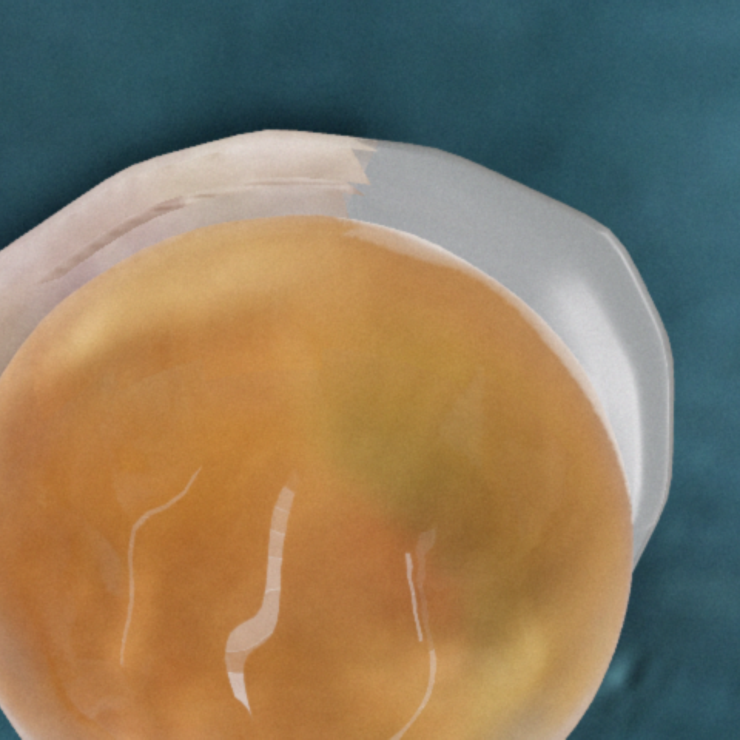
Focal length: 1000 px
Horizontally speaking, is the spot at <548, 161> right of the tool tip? Yes
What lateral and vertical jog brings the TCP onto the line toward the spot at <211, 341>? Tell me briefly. Adjust 0.6 cm left and 3.2 cm up.
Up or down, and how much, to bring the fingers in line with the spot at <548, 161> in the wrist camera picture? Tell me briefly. Nudge it 4.2 cm up.
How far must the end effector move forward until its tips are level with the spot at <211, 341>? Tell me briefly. 0.5 cm forward.
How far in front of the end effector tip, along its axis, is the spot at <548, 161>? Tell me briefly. The spot at <548, 161>: 3.8 cm.
